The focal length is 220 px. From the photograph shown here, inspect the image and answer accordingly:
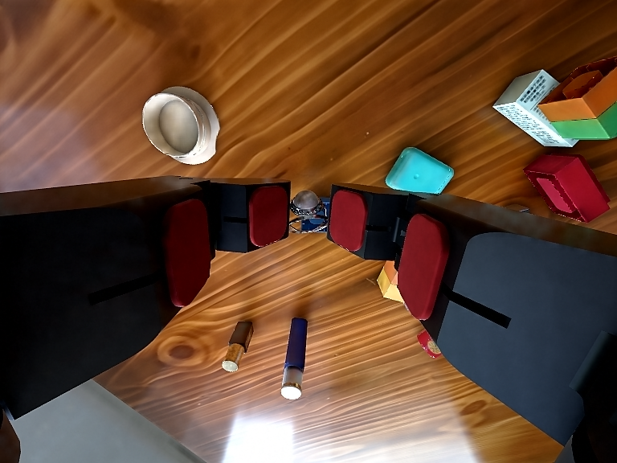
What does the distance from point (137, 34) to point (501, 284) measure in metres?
0.29

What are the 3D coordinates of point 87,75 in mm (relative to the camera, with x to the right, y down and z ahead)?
(-202, -142, 198)

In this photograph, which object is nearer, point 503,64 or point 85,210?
point 85,210

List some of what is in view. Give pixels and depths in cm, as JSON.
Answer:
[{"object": "orange brick", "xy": [595, 96], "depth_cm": 14.0}, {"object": "white lid", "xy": [175, 130], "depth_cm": 20.8}, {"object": "silver ring", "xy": [304, 209], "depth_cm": 14.6}, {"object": "white carton", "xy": [524, 111], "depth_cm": 17.3}, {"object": "red long block", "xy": [575, 177], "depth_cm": 18.3}]

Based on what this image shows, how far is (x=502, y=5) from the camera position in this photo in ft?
0.55

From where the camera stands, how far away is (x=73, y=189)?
0.206 ft

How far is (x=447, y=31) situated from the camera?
17.5cm

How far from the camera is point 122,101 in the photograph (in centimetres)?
20.6

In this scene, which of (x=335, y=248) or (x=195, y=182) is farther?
(x=335, y=248)

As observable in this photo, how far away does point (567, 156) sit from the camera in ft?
0.61

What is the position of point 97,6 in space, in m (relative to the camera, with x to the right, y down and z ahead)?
(-0.173, -0.185, 0.179)

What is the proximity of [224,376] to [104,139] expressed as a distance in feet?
1.19

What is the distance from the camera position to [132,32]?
0.18m

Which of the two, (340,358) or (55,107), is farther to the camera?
(340,358)

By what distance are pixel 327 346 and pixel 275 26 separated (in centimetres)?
36.7

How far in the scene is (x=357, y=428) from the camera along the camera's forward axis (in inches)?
15.61

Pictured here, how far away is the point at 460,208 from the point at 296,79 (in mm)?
184

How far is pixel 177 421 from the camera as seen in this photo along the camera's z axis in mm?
416
